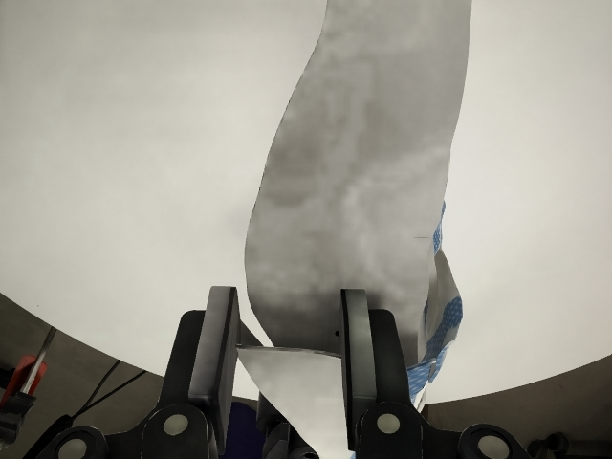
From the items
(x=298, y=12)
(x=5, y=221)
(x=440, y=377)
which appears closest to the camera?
(x=298, y=12)

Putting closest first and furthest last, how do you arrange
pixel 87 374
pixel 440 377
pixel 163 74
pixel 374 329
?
pixel 374 329 < pixel 163 74 < pixel 440 377 < pixel 87 374

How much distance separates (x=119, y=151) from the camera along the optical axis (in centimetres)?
48.6

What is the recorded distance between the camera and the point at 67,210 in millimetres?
523

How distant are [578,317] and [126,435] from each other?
0.572 meters

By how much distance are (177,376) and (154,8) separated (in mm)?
355

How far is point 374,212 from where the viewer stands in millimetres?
137

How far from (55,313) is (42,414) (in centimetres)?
147.0

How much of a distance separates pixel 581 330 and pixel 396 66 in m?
0.577

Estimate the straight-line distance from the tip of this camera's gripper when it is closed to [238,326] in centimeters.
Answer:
1.5

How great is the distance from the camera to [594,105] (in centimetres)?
45.5

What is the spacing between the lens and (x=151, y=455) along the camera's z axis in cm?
10.9

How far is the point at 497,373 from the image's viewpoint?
2.112 ft

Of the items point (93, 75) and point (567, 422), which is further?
point (567, 422)

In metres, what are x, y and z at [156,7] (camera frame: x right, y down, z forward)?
(-0.108, -0.161, 0.416)

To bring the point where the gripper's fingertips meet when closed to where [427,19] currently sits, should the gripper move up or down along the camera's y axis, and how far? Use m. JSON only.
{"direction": "up", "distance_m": 0.059}

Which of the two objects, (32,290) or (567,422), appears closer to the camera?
(32,290)

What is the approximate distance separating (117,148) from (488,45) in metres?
0.308

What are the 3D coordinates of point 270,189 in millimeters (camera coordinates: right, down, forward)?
(-8, -9, 134)

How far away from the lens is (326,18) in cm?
10.7

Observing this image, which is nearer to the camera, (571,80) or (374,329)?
(374,329)

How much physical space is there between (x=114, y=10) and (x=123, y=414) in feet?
5.482

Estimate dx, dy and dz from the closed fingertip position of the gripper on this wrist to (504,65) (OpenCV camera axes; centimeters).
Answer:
(15.5, -14.5, 28.0)

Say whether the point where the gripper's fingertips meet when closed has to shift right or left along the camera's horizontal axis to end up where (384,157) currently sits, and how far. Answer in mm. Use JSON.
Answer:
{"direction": "right", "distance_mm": 21}

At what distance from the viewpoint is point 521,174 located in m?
0.493

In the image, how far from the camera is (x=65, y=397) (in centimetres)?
179.6

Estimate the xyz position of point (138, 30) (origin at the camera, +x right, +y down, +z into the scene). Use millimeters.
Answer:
(-124, -148, 426)
